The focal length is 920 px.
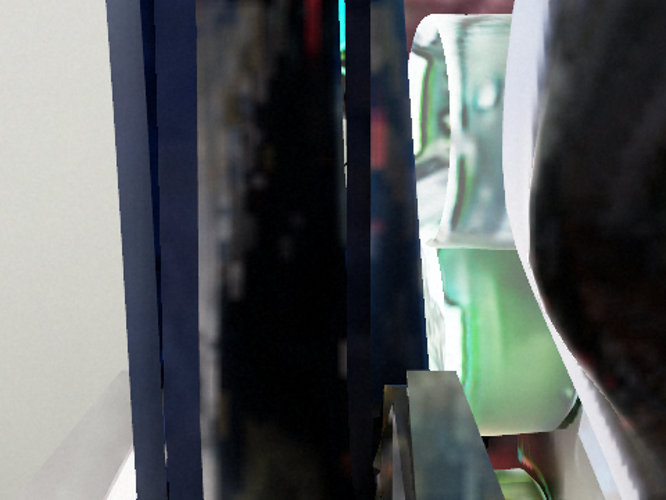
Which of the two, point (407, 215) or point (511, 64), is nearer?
point (407, 215)

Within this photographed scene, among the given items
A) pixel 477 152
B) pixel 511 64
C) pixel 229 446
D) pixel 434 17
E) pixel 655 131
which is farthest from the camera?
pixel 434 17

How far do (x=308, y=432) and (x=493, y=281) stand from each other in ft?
0.827

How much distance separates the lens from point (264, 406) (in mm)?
105

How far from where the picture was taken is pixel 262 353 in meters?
0.110

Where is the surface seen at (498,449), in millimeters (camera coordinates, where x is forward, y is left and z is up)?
(483, -88, -106)

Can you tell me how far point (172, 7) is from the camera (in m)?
0.040

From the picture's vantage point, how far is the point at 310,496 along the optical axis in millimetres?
104

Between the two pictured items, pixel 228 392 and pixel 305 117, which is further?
pixel 305 117

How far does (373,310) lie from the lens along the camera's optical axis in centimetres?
12.1

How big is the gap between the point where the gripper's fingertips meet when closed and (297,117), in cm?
4.3

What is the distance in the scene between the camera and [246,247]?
0.329ft

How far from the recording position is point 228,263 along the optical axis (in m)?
0.084

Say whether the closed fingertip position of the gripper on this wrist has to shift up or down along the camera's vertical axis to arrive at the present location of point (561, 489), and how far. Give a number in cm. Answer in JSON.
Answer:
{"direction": "down", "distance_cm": 8.4}

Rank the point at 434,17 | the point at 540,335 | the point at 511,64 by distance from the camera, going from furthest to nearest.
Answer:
1. the point at 540,335
2. the point at 434,17
3. the point at 511,64

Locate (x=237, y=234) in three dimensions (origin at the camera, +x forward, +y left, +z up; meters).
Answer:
(0.091, 0.009, 0.002)

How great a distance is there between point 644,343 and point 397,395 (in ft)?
0.141

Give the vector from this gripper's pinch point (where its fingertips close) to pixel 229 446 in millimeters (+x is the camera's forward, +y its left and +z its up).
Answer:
(1, 6, 1)

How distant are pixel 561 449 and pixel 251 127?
34.0cm

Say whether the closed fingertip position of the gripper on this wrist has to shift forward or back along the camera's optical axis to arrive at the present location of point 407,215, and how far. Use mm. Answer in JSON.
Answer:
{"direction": "forward", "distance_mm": 47}

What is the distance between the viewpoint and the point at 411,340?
13.7 cm

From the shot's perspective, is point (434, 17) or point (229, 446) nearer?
point (229, 446)

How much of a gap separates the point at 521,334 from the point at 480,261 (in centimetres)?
3.3

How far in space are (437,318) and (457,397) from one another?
0.311 metres

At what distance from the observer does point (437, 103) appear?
1.226 feet

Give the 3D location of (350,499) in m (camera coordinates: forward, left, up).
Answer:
(0.079, -0.002, -0.022)

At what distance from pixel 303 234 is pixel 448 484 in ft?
0.199
